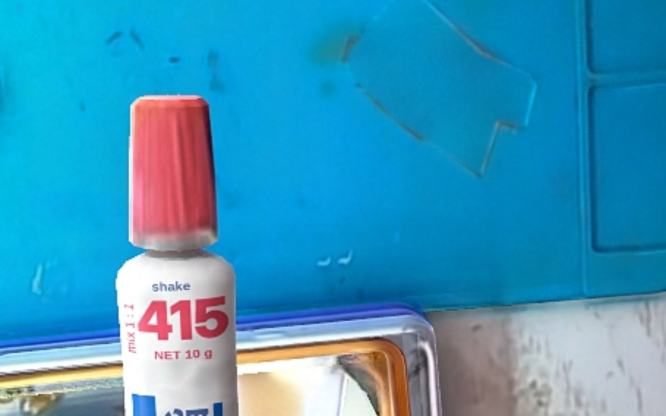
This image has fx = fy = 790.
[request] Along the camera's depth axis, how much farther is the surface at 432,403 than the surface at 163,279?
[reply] approx. 7.4 cm
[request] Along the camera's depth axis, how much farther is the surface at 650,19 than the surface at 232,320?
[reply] approx. 8.4 cm
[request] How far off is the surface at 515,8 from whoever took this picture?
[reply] approx. 17.4 cm
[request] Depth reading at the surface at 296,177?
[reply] approx. 17.1 cm
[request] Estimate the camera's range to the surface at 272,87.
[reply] approx. 17.0 cm
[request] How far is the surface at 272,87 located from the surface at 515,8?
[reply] approx. 5.4 cm
